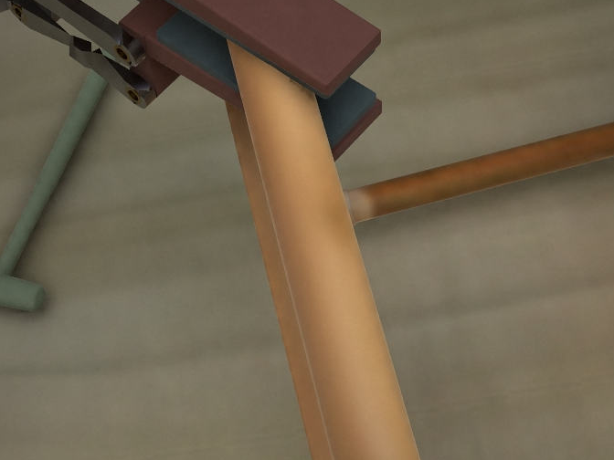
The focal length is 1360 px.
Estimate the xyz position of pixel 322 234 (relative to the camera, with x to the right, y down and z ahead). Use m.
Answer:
(0.004, 0.001, 0.301)

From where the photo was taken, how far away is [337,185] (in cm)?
31.3

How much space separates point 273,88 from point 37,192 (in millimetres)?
453

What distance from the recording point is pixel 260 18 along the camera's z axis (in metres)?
0.32

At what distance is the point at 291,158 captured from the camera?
31.3 cm

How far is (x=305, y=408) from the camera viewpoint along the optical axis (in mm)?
346

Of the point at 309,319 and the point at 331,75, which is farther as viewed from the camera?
the point at 331,75

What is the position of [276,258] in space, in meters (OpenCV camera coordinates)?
(-0.008, 0.008, 0.369)

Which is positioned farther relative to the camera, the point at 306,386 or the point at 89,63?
the point at 89,63

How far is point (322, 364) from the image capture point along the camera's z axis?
287mm

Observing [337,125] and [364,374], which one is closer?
[364,374]

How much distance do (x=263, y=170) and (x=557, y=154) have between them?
39.8 centimetres

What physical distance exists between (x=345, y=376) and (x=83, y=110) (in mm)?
524

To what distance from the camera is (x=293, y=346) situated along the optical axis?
35.5 centimetres

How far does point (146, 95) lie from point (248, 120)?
0.06 metres

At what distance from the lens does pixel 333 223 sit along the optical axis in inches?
11.96

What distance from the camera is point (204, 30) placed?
0.36 meters
